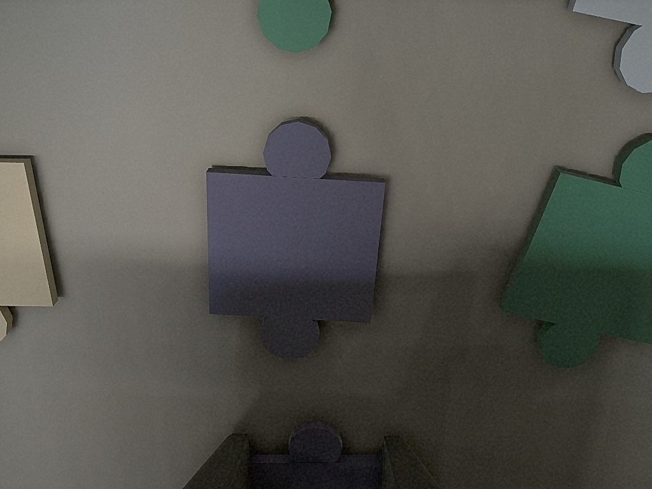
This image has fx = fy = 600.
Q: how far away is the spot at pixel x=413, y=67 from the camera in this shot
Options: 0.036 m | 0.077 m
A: 0.077 m
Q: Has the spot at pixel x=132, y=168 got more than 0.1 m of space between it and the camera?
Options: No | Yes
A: No
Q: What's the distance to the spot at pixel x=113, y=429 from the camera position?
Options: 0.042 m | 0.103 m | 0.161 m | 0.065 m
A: 0.103 m
